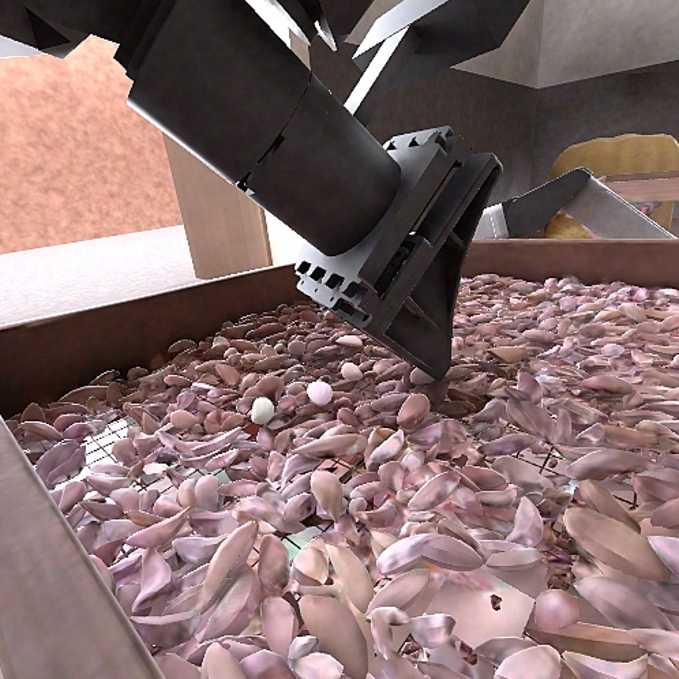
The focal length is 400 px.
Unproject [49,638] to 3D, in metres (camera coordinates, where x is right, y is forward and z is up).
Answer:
(-0.048, 0.065, -0.049)

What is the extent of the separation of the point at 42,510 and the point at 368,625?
0.099 meters

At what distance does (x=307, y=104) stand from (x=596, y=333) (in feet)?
0.859

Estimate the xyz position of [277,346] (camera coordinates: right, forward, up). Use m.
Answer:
(-0.053, 0.341, -0.006)

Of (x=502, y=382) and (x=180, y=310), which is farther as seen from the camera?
(x=180, y=310)

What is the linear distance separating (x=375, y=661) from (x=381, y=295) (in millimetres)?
135

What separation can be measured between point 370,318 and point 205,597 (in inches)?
4.79

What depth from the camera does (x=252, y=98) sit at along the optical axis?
142mm

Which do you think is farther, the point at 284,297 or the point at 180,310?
the point at 284,297

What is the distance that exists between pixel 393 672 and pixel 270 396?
0.162 meters

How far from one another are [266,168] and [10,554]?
14.2cm

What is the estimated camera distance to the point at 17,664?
0.200 feet

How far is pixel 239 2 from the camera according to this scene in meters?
0.138

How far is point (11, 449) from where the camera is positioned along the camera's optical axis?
0.119 meters

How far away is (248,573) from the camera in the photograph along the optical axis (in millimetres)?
137

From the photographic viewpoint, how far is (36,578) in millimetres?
76

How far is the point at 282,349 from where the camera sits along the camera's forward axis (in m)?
0.338

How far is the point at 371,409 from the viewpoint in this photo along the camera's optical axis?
0.739 feet

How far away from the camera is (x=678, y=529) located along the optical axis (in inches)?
5.50

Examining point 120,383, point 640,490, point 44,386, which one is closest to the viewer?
point 640,490

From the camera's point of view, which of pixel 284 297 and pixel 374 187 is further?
pixel 284 297

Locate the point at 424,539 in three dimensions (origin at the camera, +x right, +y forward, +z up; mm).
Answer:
(28, 133, -67)

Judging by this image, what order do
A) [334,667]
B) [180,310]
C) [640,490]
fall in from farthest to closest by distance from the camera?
1. [180,310]
2. [640,490]
3. [334,667]
